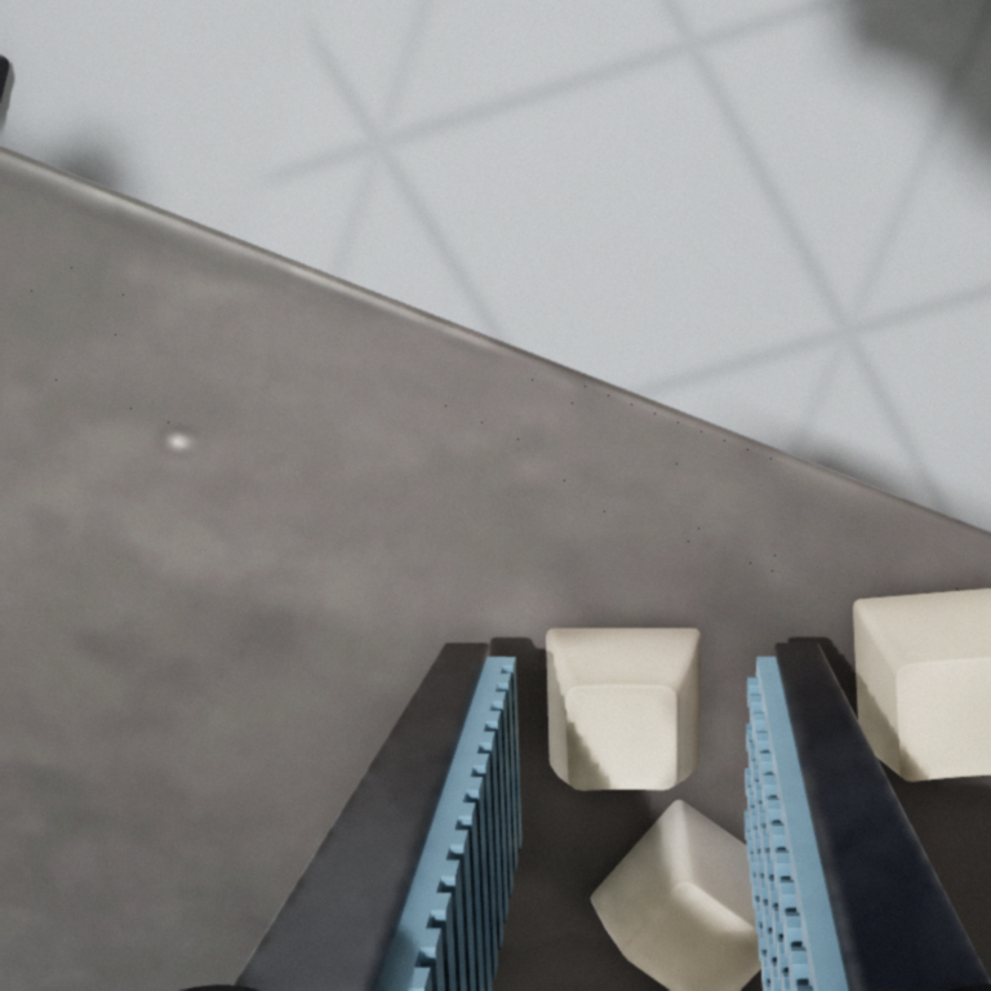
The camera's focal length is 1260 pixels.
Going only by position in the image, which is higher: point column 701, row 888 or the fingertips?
the fingertips
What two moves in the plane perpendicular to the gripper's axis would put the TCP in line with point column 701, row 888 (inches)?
right: 0.3; down: 0.8
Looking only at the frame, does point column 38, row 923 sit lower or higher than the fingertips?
lower
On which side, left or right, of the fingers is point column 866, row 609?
right
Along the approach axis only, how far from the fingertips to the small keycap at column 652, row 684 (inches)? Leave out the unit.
0.3
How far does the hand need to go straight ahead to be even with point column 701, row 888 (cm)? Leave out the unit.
0.6
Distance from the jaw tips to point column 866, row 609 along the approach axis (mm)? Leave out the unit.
16
